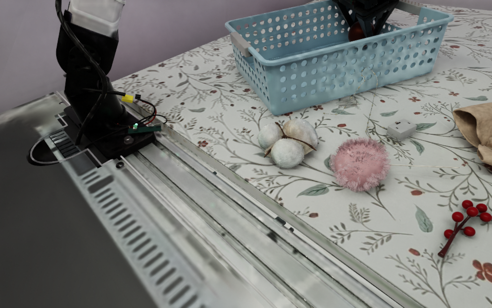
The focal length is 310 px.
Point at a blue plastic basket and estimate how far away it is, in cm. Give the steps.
Pixel: (305, 86)
Endpoints: (239, 71), (447, 26)
Size in the image = √((447 - 239)² + (71 - 26)²) = 213 px
Real size ≈ 31.6 cm
Distance = focal length × real size / size in the image = 310 × 31.6 / 213 = 46.0 cm
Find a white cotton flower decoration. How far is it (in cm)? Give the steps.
Pixel: (285, 150)
Endpoints: (263, 150), (317, 134)
Size in the image = √((317 - 263)² + (150 - 134)²) = 56 px
Real size ≈ 6.6 cm
Distance = focal length × real size / size in the image = 310 × 6.6 / 56 = 36.5 cm
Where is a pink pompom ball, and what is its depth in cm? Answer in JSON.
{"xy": [364, 167], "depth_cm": 29.2}
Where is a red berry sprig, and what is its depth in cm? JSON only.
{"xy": [456, 215], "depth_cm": 25.6}
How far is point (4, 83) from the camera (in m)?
0.542
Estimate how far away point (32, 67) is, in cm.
56.0
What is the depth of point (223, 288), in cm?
24.6
